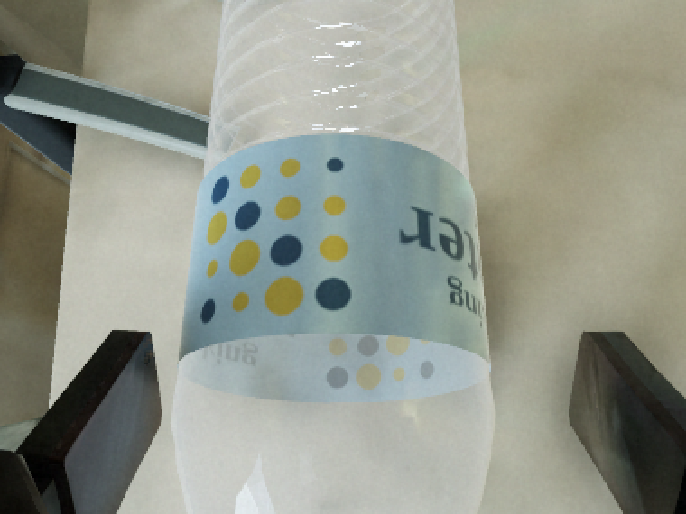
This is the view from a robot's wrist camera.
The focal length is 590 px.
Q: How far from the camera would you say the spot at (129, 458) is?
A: 0.102 meters
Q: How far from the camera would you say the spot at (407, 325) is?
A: 0.095 meters
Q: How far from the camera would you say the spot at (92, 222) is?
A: 0.203 meters
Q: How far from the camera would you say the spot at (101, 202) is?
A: 0.205 meters
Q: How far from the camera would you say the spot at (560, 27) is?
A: 0.170 meters
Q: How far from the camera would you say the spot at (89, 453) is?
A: 0.086 meters
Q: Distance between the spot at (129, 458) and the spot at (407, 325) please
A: 0.053 meters
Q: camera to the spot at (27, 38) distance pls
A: 0.703 meters
